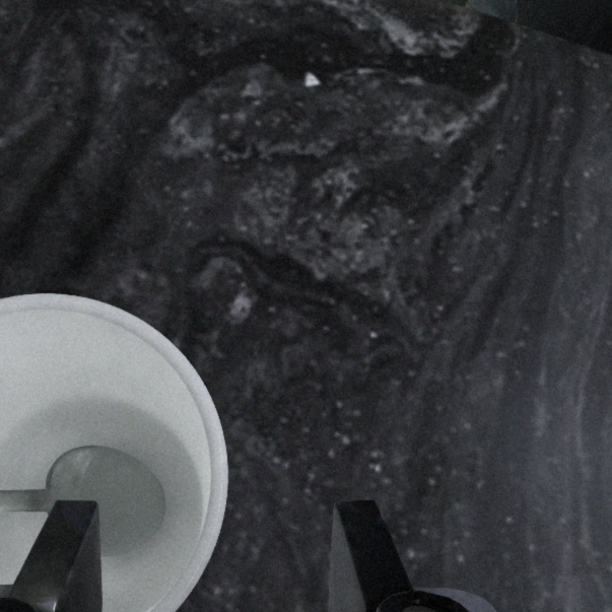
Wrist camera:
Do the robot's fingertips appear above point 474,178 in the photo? No
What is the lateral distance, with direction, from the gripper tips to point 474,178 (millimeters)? Right by 86 mm
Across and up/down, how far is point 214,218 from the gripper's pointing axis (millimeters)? Left by 2 mm and up by 47 mm
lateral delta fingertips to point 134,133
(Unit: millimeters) Left by 29 mm
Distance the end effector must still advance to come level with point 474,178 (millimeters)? 163 mm
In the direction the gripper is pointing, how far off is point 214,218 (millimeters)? 156 mm
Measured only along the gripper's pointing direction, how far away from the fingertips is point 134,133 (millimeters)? 170 mm
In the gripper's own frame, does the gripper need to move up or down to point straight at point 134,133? Up
